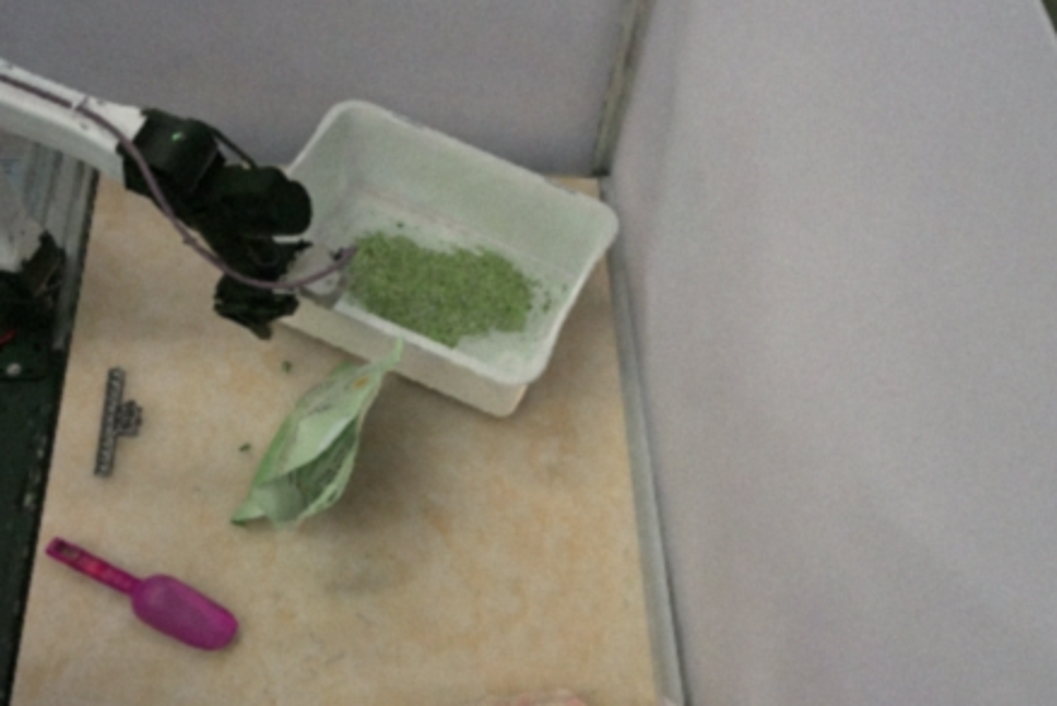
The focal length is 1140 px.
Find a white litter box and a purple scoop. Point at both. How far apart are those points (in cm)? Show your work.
White litter box: at (434, 201), depth ≈ 165.7 cm
Purple scoop: at (184, 606), depth ≈ 127.3 cm
Offset across the image ≈ 53.6 cm
Depth offset = 165.7 - 127.3 = 38.4 cm
Straight-line distance = √(offset across the image² + depth offset²) = √(53.6² + 38.4²) = 65.9 cm
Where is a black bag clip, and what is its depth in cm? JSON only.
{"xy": [111, 422], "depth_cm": 139.5}
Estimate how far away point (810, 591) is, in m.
1.00
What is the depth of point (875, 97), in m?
0.85
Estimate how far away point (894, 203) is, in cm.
82.3
